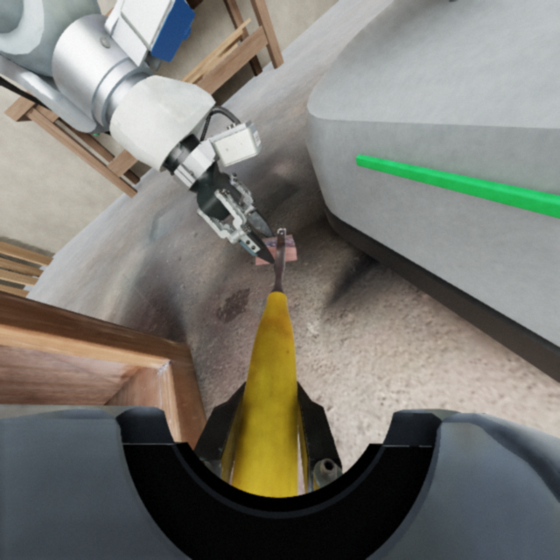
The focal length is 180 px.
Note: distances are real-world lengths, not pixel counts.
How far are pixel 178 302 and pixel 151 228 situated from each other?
0.78 metres

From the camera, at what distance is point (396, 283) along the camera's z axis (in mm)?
314

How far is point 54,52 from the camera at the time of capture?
135 millimetres

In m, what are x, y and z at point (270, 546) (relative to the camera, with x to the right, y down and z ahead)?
(-0.001, 0.015, 0.011)

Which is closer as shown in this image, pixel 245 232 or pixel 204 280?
pixel 245 232

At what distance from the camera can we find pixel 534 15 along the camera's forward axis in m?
0.10

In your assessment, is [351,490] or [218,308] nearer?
[351,490]

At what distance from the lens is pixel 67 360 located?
1.045 ft

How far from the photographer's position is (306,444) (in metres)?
0.07

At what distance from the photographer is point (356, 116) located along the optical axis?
0.576ft

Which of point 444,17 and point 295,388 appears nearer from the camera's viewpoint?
point 295,388

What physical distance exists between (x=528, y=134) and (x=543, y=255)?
7.3 cm

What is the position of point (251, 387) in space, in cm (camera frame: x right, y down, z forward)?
(-1.6, 6.1, 10.5)

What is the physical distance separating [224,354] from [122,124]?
15.29 inches

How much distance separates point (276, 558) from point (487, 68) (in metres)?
0.21

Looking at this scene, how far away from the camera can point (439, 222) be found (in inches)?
6.29

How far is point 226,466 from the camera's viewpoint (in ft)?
0.24

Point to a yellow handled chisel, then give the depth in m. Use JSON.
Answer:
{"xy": [271, 353], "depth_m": 0.120}
